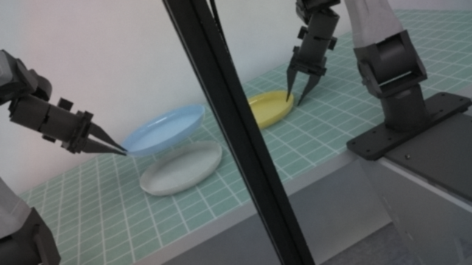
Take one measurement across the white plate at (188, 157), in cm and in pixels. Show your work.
True size: about 18.0 cm
Edges: (142, 188), (221, 149)
Apparent size = sqrt((221 - 142)^2 + (188 - 149)^2) = 88 px
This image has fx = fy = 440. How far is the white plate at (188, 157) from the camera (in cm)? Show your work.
Depth = focal length * true size / apparent size = 440 * 18.0 / 88 = 90.0 cm
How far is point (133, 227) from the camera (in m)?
0.782
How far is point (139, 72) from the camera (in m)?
1.198
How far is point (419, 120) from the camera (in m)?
0.672
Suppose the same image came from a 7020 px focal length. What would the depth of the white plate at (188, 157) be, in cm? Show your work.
Depth = focal length * true size / apparent size = 7020 * 18.0 / 88 = 1435.9 cm
